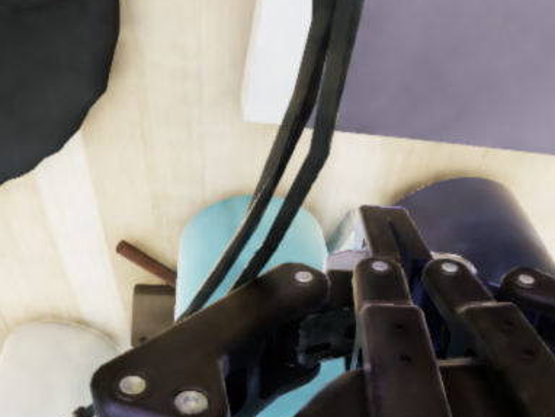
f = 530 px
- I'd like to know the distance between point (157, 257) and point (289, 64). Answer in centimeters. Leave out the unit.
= 13.4
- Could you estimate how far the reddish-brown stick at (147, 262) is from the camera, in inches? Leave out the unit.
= 10.3
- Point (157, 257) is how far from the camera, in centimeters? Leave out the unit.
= 27.0
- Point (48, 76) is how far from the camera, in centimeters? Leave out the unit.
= 17.4
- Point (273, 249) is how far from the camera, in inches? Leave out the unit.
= 4.4
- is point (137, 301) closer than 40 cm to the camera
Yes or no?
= Yes
